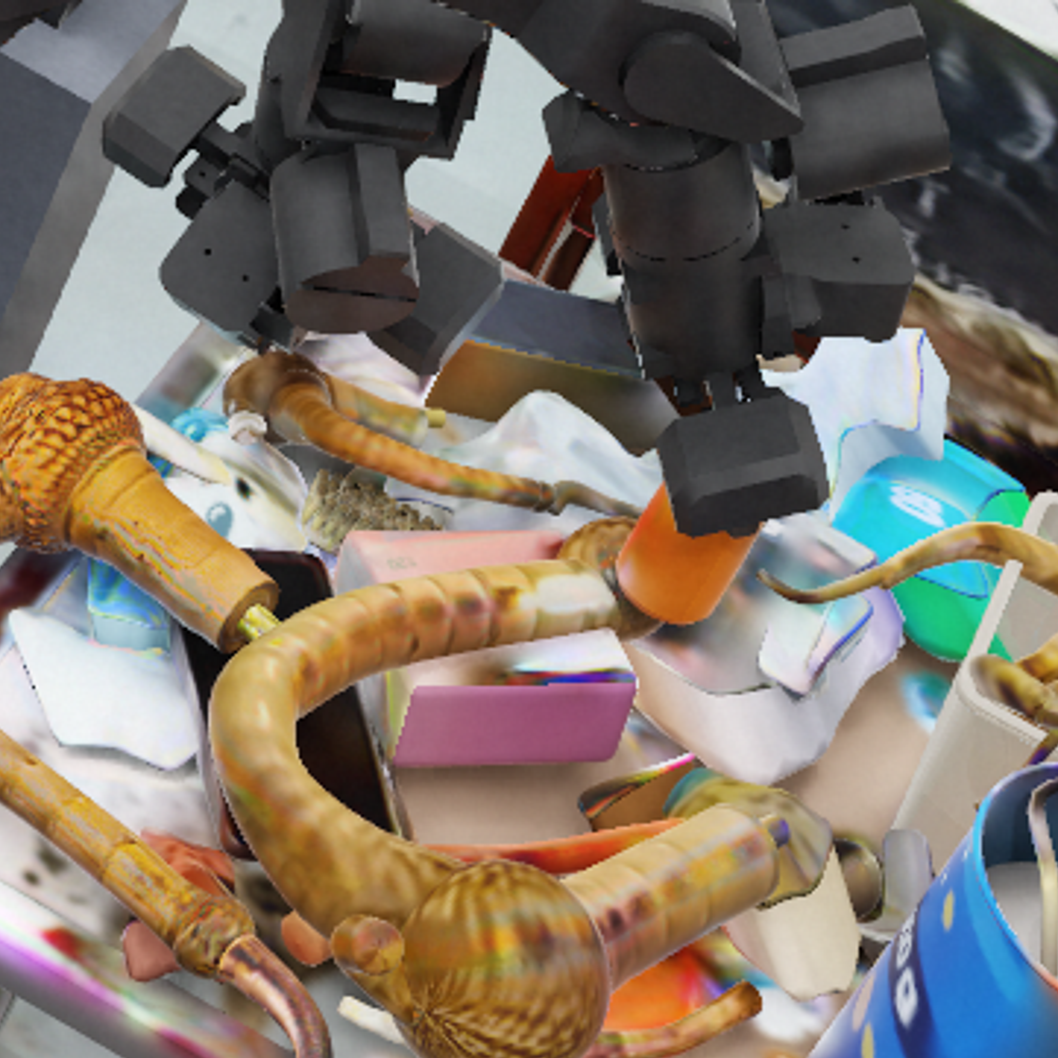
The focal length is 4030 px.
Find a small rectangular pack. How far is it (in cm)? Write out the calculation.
Position in the image: (520, 719)
Edges: (375, 734), (635, 689)
Apparent size = √((635 - 375)² + (734 - 689)²) = 264 px
Actual size ≈ 11.4 cm
Depth = focal length · actual size / apparent size = 4030 · 11.4 / 264 = 174.0 cm
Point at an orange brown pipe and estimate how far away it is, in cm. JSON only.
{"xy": [57, 470], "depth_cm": 169.7}
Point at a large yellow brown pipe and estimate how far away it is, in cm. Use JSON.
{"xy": [467, 1003], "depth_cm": 155.6}
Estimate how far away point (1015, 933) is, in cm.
162.3
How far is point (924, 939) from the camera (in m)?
1.610
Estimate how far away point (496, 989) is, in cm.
155.3
